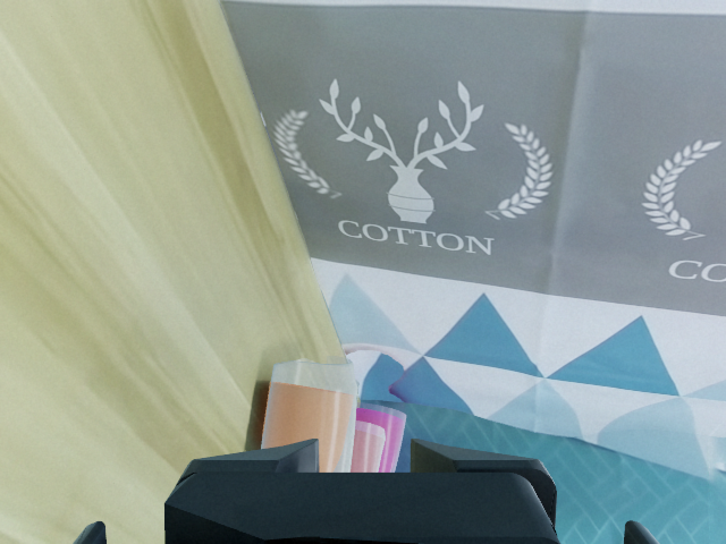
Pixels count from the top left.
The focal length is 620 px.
I'm trying to figure out if the spot at pixel (x=114, y=457) or the spot at pixel (x=212, y=102) is closer to the camera. Which?
(a) the spot at pixel (x=114, y=457) (b) the spot at pixel (x=212, y=102)
-> a
Who is nearer to the camera, the spot at pixel (x=195, y=112) or the spot at pixel (x=110, y=377)?
(a) the spot at pixel (x=110, y=377) (b) the spot at pixel (x=195, y=112)
-> a
Could you estimate how far the spot at pixel (x=487, y=537) is from the camera?
(a) 73 centimeters (b) 37 centimeters (c) 10 centimeters (d) 19 centimeters
-> c
